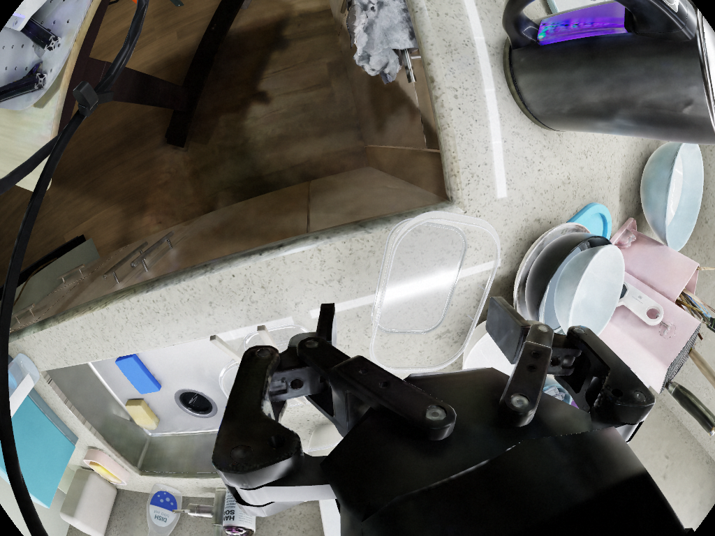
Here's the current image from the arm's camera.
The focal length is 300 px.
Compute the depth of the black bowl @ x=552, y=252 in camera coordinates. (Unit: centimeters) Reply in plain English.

From the lens, the black bowl @ x=552, y=252 is about 32.1 centimeters away.

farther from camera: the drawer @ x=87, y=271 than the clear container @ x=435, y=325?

Yes.

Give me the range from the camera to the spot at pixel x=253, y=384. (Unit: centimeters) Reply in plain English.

The scene depth at the spot at pixel x=253, y=384 is 8.6 centimeters.

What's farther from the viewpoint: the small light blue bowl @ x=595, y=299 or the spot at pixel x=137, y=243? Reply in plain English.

Between the small light blue bowl @ x=595, y=299 and the spot at pixel x=137, y=243, the greater distance from the camera belongs to the spot at pixel x=137, y=243.

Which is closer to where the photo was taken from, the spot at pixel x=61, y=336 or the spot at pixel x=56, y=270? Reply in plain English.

From the camera's viewpoint, the closer of the spot at pixel x=61, y=336 and the spot at pixel x=56, y=270 is the spot at pixel x=61, y=336.

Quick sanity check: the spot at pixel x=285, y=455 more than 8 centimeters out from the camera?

No.

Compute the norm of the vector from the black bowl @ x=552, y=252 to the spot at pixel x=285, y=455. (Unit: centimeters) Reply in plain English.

The vector from the black bowl @ x=552, y=252 to the spot at pixel x=285, y=455 has a length of 37.9 centimeters.

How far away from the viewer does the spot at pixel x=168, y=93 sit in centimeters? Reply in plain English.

Along the camera's viewing axis, the spot at pixel x=168, y=93 is 64.7 centimeters out.

